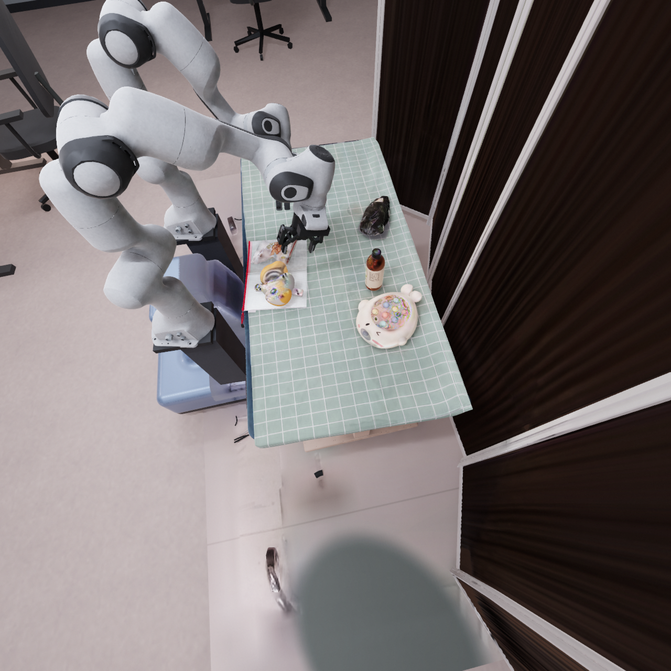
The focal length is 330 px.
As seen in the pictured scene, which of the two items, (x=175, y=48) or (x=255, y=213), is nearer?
(x=175, y=48)

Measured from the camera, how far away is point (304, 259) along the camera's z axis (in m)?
1.318

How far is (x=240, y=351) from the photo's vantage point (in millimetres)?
1486

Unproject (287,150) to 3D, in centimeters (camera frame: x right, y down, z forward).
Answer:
(-12.3, -47.1, 83.3)

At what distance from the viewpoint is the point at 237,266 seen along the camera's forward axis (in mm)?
1682

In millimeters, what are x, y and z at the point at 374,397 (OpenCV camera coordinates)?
(124, 199, 1054)

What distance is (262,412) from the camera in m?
1.049

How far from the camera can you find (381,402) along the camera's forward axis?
1045mm

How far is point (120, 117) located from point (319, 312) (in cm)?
76.7

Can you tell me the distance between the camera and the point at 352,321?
118.3 centimetres

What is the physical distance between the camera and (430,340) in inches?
44.28

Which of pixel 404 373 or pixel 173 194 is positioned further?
pixel 173 194

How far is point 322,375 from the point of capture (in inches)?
43.14

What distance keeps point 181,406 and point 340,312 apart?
980mm

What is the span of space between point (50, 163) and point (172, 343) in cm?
63.4

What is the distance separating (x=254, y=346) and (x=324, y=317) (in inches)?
10.56

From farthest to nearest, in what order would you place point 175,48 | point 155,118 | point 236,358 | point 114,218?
point 236,358
point 175,48
point 114,218
point 155,118
